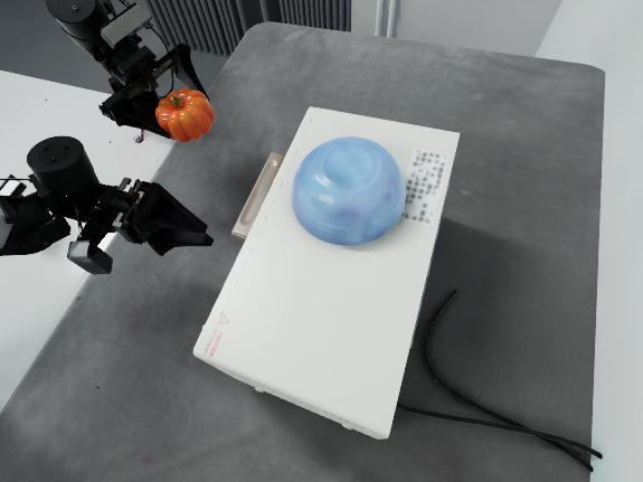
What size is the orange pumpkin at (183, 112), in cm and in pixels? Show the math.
Actual size ≈ 7.3 cm
Edges: (168, 94), (202, 135)
Apparent size = √((202 - 168)² + (135 - 94)²) = 53 px
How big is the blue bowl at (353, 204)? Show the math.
Actual size ≈ 12.5 cm
Edges: (291, 191), (405, 191)
Apparent size = 405 - 291 = 114 px
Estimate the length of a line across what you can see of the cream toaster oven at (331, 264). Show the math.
Actual size ≈ 21.8 cm
Edges: (238, 240), (425, 288)
Apparent size = √((425 - 238)² + (288 - 240)²) = 193 px
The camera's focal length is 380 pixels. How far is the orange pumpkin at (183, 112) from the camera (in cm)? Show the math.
Depth = focal length · actual size / apparent size = 380 · 7.3 / 53 = 52.3 cm
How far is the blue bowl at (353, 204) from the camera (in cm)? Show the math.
Depth = focal length · actual size / apparent size = 380 · 12.5 / 114 = 41.7 cm
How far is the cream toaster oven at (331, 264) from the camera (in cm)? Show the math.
Depth = focal length · actual size / apparent size = 380 · 21.8 / 193 = 42.9 cm
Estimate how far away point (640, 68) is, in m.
0.62
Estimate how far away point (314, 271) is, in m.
0.41
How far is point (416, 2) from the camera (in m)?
1.48
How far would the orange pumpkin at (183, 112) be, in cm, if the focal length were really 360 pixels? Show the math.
Depth = focal length · actual size / apparent size = 360 · 7.3 / 53 = 49.6 cm
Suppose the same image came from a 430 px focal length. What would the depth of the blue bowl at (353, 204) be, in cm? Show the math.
Depth = focal length · actual size / apparent size = 430 · 12.5 / 114 = 47.1 cm
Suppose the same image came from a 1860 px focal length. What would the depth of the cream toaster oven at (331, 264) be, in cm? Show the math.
Depth = focal length · actual size / apparent size = 1860 · 21.8 / 193 = 210.1 cm
